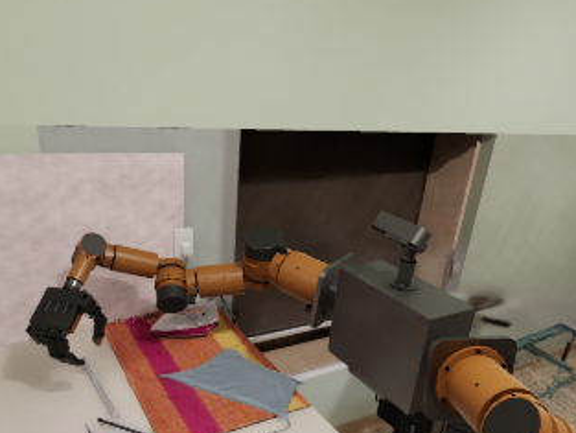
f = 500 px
Measured point to point, the striped woven mat at pixel [162, 409] and the spot at pixel [254, 74] are 1.17 metres apart.
Comparing the striped woven mat at pixel [162, 409] and the spot at pixel [284, 214], the smaller distance from the camera belongs to the striped woven mat at pixel [162, 409].
The nearer to the camera, of the blue-grey cloth at pixel [254, 389] and the spot at pixel [254, 74], is the blue-grey cloth at pixel [254, 389].
In this photo, of the spot at pixel [337, 426] and the spot at pixel [304, 417], the one closer to the camera is the spot at pixel [304, 417].
